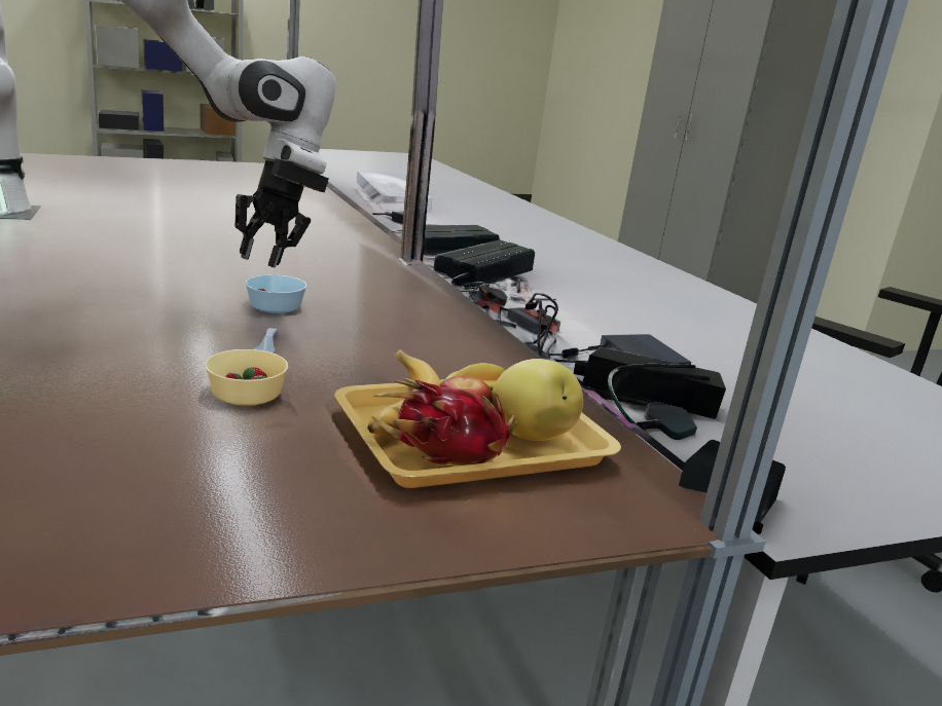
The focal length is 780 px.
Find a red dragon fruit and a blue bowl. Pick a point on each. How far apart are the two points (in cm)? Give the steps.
Red dragon fruit: at (449, 435), depth ≈ 94.6 cm
Blue bowl: at (281, 297), depth ≈ 147.8 cm
Offset across the image ≈ 35.5 cm
Depth offset = 147.8 - 94.6 = 53.2 cm
Total distance = √(offset across the image² + depth offset²) = √(35.5² + 53.2²) = 64.0 cm
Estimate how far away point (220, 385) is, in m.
1.100
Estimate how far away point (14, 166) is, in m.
2.021
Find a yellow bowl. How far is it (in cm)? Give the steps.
Position in the image: (214, 371)
Opposite edges: (208, 377), (284, 377)
Size in pixels = 284 - 208 = 76 px
Actual size ≈ 10.6 cm
Depth = focal length · actual size / size in pixels = 780 · 10.6 / 76 = 108.8 cm
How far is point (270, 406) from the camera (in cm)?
112.4
